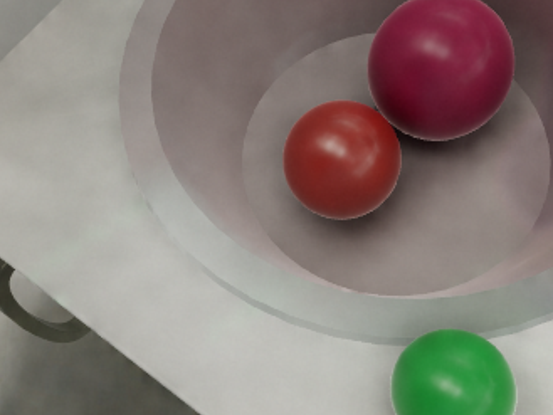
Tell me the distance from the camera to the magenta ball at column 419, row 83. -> About 8.1 in.
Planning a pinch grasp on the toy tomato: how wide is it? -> About 1.5 in.
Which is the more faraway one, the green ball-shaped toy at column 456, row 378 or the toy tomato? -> The toy tomato.
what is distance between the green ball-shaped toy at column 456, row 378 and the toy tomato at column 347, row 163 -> About 3.3 in.
